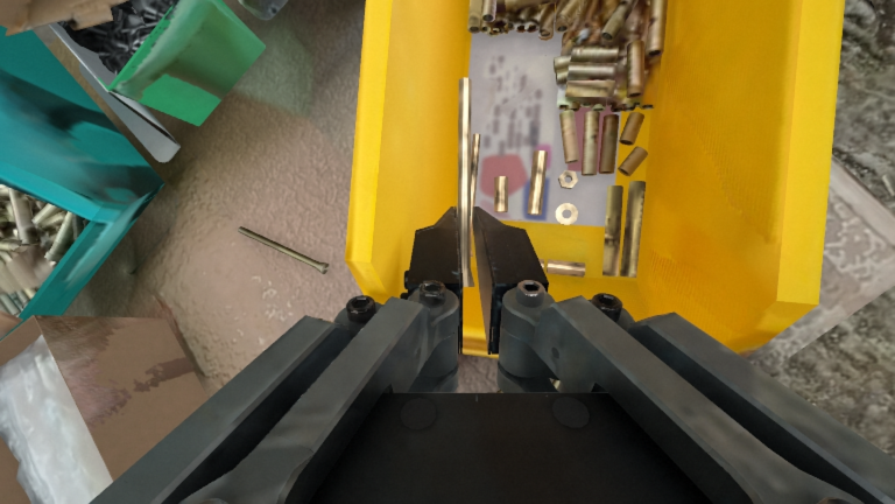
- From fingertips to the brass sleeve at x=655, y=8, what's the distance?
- 0.163 m
